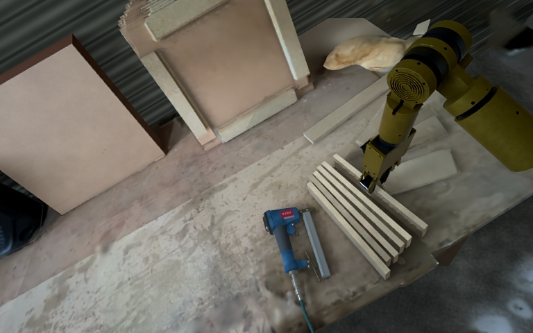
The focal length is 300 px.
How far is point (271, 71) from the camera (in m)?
1.00
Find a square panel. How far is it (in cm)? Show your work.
Position in the image: (49, 152)
Opposite edges: (28, 69), (100, 192)
Span in pixels = sqrt((100 - 28)^2 + (192 - 69)^2) = 143 px
Real span: about 46.0 cm
Distance = focal length * real span / span in pixels = 300 * 46.0 / 143 = 96.5 cm
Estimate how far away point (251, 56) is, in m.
0.95
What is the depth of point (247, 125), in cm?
106.7
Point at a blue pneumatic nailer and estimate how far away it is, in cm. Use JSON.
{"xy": [272, 221], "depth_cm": 79.8}
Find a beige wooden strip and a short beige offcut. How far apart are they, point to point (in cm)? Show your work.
Beige wooden strip: at (382, 197), depth: about 75.2 cm
Short beige offcut: at (440, 162), depth: about 78.9 cm
Difference across the image: about 18.8 cm
Depth difference = 78.9 - 75.2 = 3.7 cm
Distance = sqrt(difference across the image^2 + depth difference^2) = sqrt(18.8^2 + 3.7^2) = 19.2 cm
